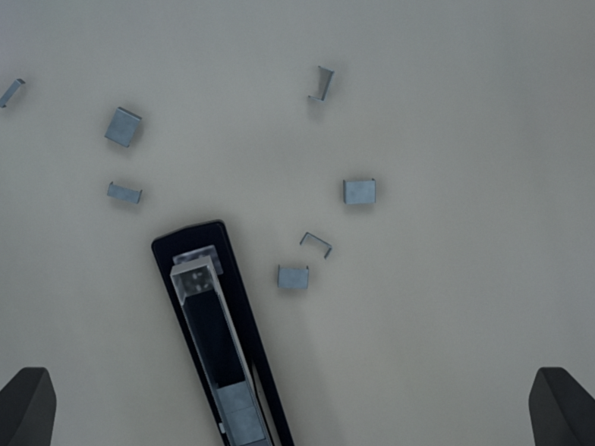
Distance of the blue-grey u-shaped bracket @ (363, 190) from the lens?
30.4 cm

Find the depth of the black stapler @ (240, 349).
29.3 cm

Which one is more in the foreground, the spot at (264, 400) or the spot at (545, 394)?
the spot at (545, 394)

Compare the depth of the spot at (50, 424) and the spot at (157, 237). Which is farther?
the spot at (157, 237)

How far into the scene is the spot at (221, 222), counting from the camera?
30.1 cm

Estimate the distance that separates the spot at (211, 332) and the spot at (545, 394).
18.8 cm

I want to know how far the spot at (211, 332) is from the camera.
29.5 cm

